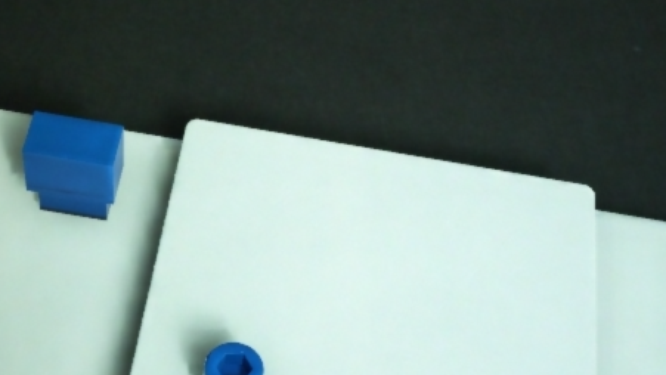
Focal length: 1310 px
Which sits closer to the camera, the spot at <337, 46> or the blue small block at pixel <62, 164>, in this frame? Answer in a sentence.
The blue small block at pixel <62, 164> is nearer the lens.

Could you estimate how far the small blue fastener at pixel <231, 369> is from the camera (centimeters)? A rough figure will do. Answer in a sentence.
The depth is 28cm.

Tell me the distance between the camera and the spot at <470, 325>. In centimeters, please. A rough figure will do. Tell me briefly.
About 31cm.

